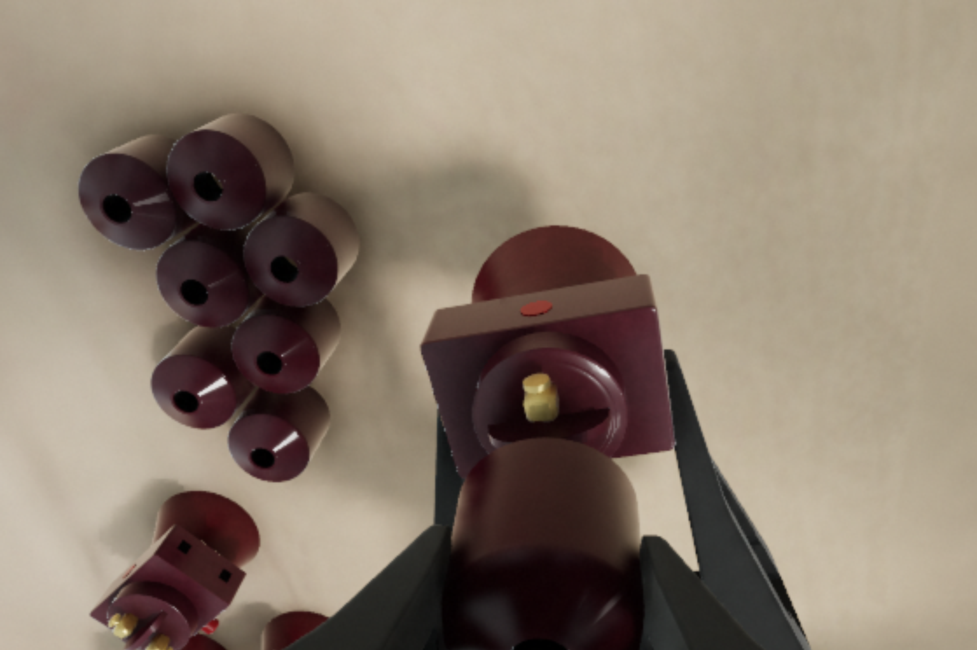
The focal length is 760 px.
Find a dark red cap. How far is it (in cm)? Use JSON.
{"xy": [581, 568], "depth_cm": 9.9}
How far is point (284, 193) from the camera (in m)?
0.24
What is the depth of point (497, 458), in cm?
11.9
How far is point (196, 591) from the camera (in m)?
0.28
